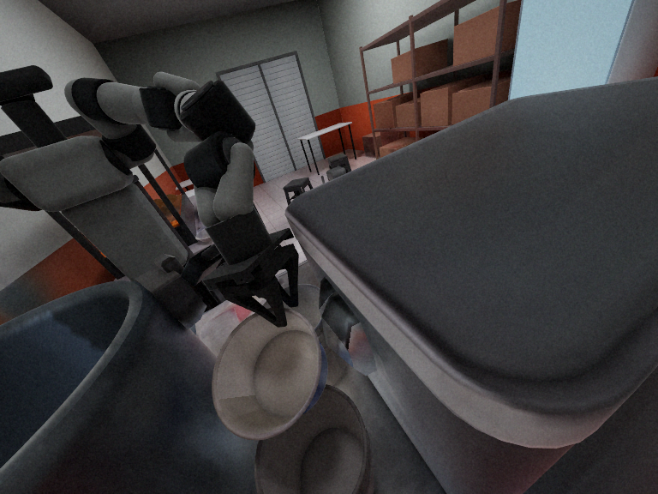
Of the surface at [407, 358] and the surface at [595, 418], the one with the larger depth is the surface at [407, 358].
The distance from the camera to the surface at [38, 395] is 35.9 cm.
Along the camera's viewing axis, the surface at [623, 315] is 8.3 cm out.
